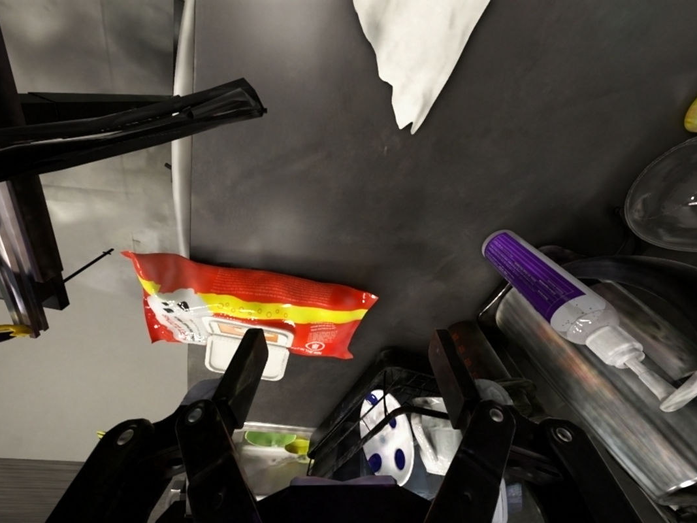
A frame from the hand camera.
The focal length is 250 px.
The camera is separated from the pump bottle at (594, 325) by 0.197m.
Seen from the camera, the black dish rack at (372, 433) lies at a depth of 0.356m.
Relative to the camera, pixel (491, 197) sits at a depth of 0.294m.
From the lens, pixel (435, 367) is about 0.120m away.
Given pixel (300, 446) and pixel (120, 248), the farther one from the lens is pixel (120, 248).
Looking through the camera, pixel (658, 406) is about 0.204m away.
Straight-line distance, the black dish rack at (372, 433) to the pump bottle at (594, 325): 0.303m.
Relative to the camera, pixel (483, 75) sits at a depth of 0.228m.
